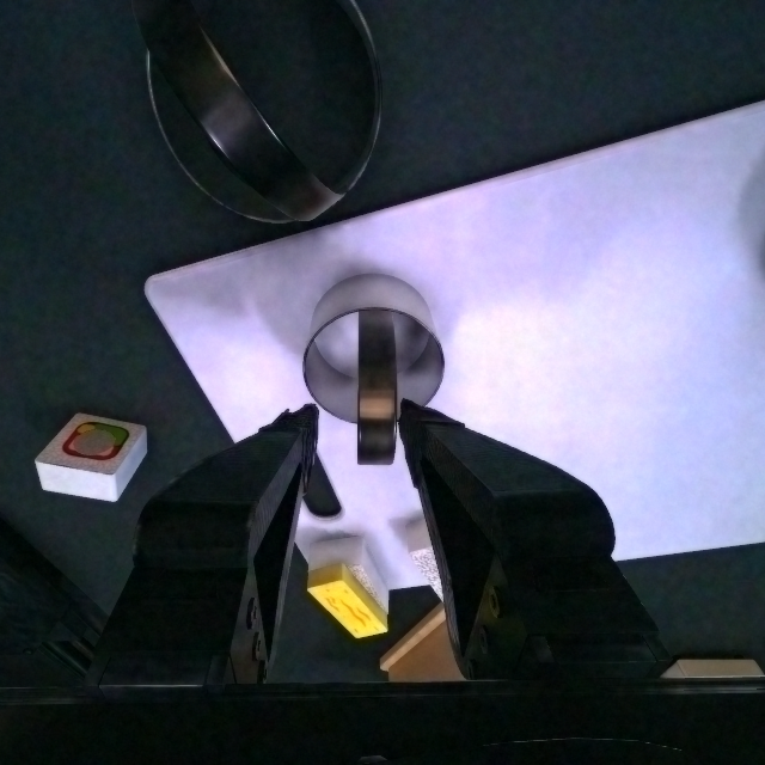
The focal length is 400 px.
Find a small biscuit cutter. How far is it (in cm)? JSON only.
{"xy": [380, 383], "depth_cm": 12.1}
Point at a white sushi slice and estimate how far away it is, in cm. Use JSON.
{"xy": [65, 464], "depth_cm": 19.5}
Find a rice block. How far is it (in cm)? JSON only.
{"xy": [352, 556], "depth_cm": 26.2}
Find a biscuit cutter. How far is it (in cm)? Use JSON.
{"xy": [193, 101], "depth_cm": 7.7}
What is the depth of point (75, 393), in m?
0.22
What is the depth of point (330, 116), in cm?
14.3
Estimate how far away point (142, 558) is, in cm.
6.8
